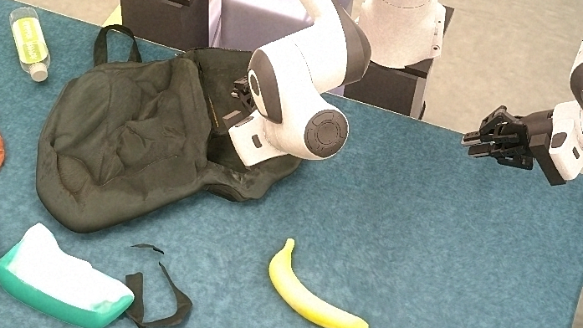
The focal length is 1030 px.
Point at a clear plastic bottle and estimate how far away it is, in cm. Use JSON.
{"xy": [34, 46], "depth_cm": 190.9}
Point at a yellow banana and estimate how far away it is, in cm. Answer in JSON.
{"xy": [314, 313], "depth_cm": 157.2}
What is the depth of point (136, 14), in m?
2.149
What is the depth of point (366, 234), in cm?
171.2
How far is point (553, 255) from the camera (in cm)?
169.8
